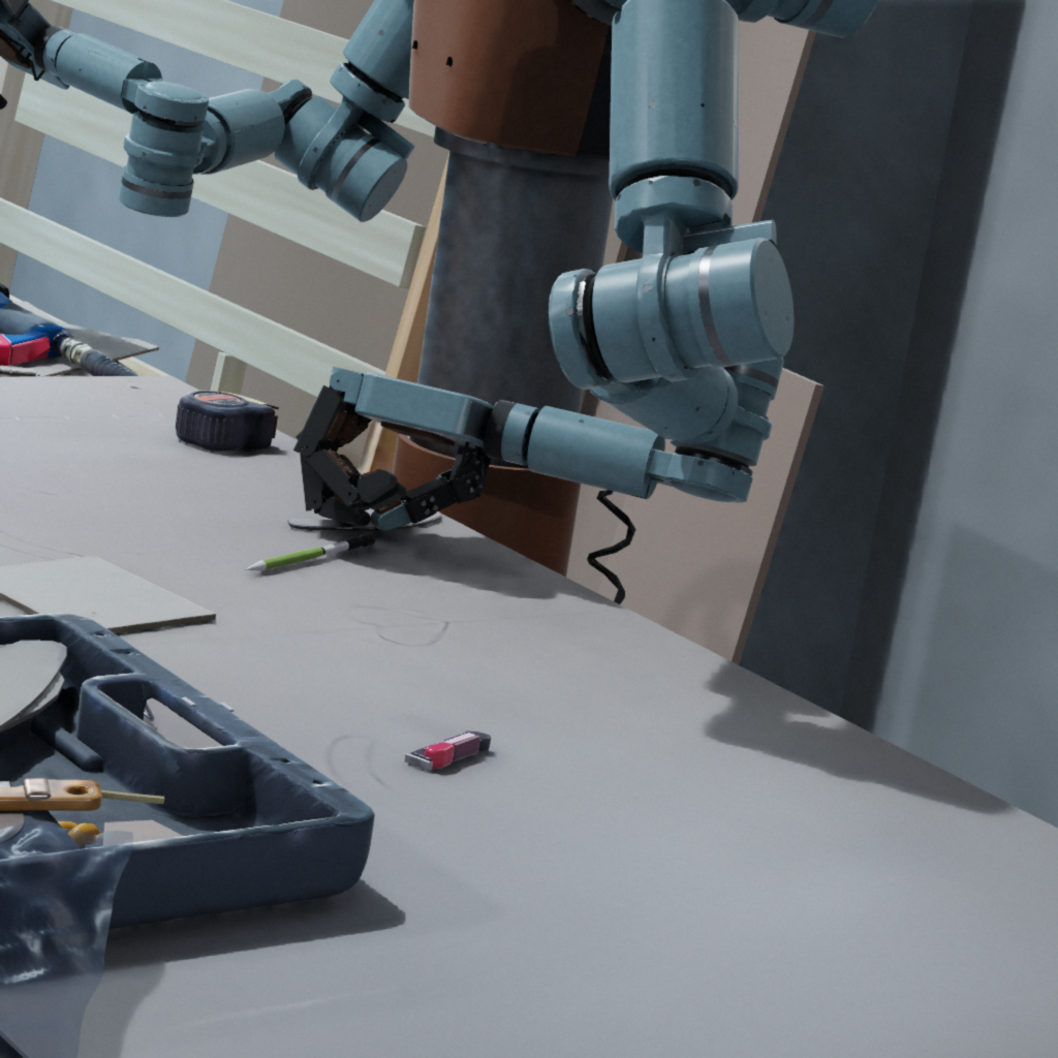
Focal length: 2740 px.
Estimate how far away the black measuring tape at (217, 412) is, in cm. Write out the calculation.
Actual span ~ 8.1 cm
Edges: (176, 415), (275, 429)
Span in the image = sqrt((275 - 176)**2 + (429 - 415)**2) = 100 px
Distance from the camera = focal length * actual span / span in the image = 2740 * 8.1 / 100 = 221.9 cm
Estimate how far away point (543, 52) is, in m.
2.067
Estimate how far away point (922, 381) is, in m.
3.643
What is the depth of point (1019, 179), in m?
3.485
